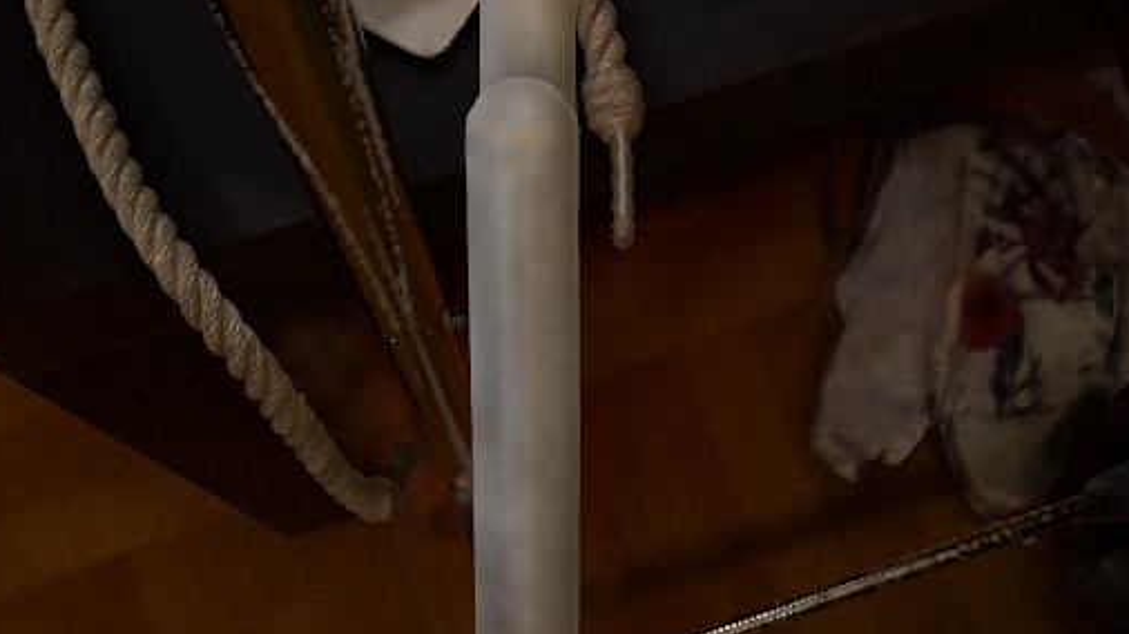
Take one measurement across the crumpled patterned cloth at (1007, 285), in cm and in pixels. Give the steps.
Real size ≈ 22.4 cm
Opposite edges: (948, 454), (1064, 127)
Size in pixels = √((1064 − 948)² + (454 − 127)²) = 347 px
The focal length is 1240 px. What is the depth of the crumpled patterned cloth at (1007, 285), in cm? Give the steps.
Depth = focal length × real size ÷ size in pixels = 1240 × 22.4 ÷ 347 = 80.0 cm
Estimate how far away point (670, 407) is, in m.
0.805
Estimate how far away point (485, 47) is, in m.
0.086
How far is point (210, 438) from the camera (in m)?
0.519
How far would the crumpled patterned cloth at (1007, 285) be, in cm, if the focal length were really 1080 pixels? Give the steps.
Depth = focal length × real size ÷ size in pixels = 1080 × 22.4 ÷ 347 = 69.7 cm
